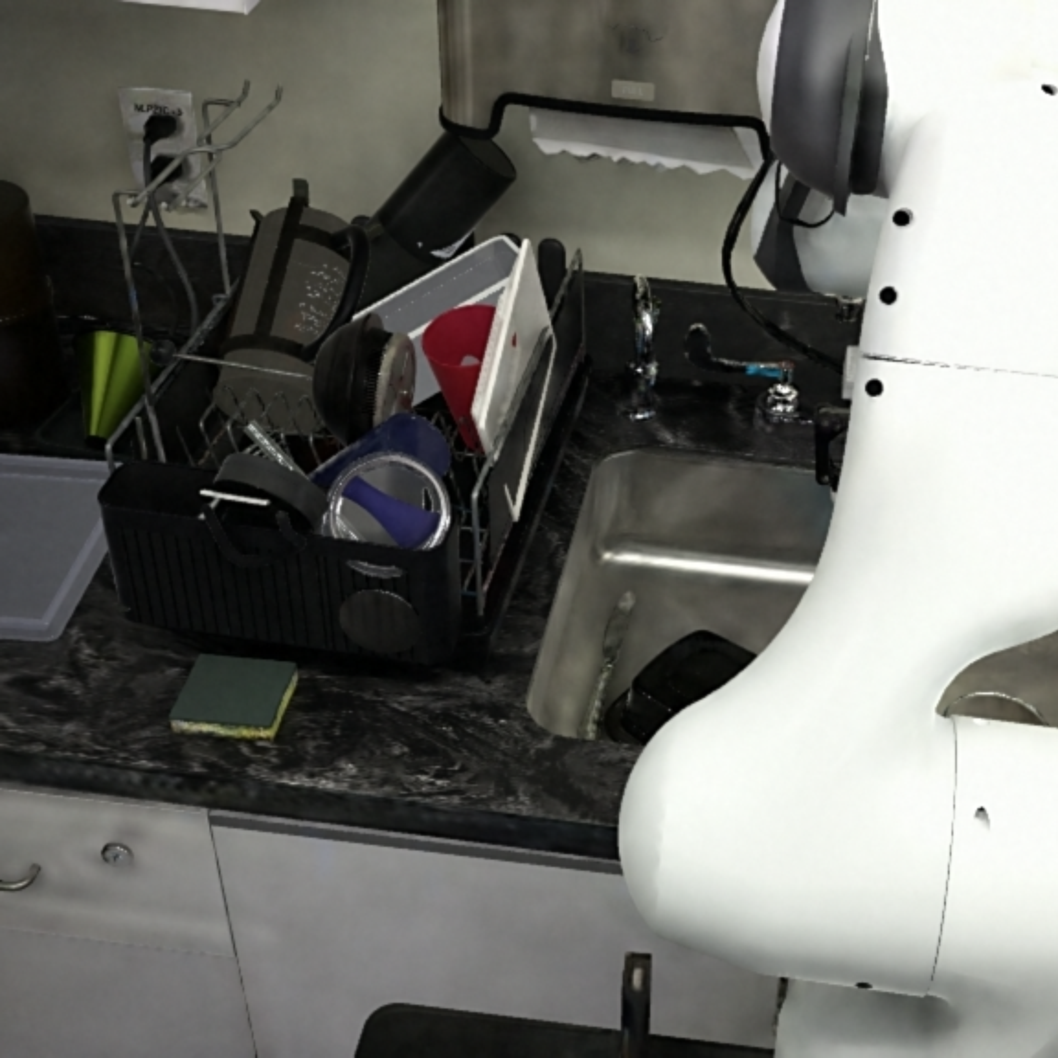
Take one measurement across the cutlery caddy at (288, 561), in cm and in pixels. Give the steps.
Actual span ≈ 25.9 cm
Endpoints: (105, 535), (460, 587)
Apparent span = √((460 - 105)² + (587 - 535)²) = 359 px
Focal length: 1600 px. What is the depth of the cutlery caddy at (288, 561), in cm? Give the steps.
Depth = focal length × actual span / apparent span = 1600 × 25.9 / 359 = 115.4 cm
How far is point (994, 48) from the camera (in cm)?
63.5
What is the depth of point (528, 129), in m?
1.49
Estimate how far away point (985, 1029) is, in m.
0.63
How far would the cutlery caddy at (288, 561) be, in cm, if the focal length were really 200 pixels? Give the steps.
Depth = focal length × actual span / apparent span = 200 × 25.9 / 359 = 14.4 cm
